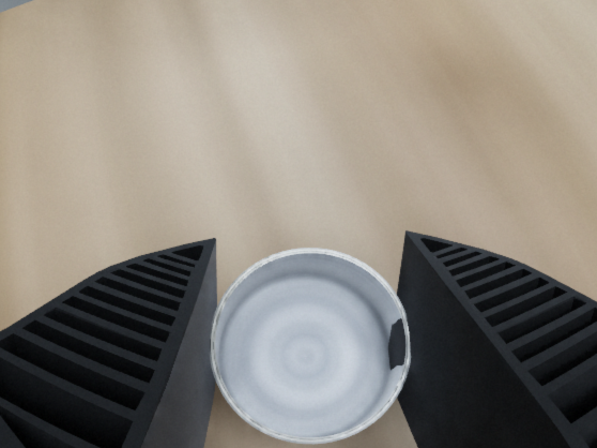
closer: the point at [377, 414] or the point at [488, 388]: the point at [488, 388]
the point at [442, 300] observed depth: 0.067 m
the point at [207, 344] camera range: 0.074 m
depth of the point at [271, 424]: 0.086 m
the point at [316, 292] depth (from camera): 0.096 m
